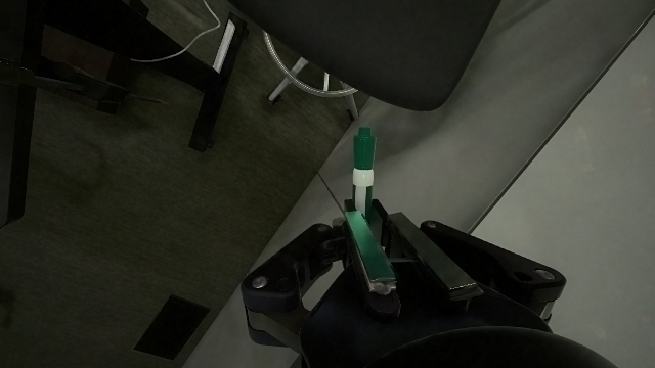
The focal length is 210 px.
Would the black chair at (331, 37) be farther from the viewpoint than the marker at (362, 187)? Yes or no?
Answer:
Yes
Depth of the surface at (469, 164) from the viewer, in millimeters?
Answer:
329 mm or so.
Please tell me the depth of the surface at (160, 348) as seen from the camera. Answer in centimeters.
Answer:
The depth is 126.0 cm.
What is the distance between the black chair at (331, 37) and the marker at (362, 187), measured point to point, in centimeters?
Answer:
Just about 28.0 cm.
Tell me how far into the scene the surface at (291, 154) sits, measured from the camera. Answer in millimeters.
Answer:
Somewhere near 1092 mm.
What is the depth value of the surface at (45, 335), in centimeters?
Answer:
It's about 111.4 cm away.
